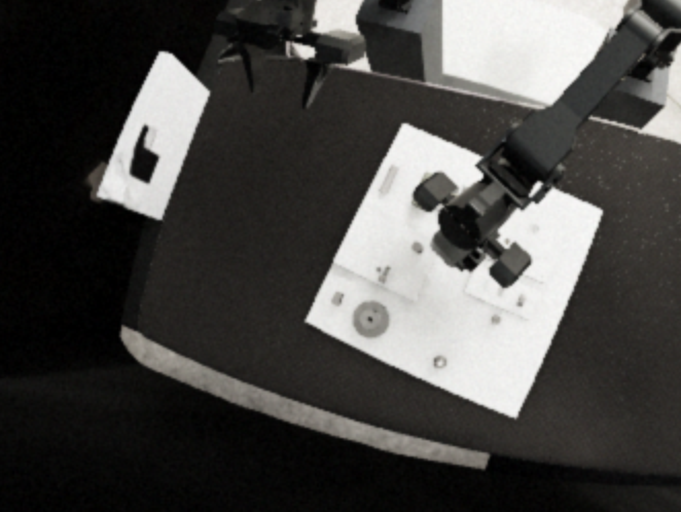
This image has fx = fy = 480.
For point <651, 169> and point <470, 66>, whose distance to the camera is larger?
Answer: Point <470, 66>.
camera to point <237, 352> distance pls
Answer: 84.3cm.
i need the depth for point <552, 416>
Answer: 71.5cm.
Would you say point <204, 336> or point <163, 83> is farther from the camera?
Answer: Point <163, 83>.
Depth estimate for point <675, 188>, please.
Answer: 69.7cm.
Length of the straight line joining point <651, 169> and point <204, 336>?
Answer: 86.4cm.
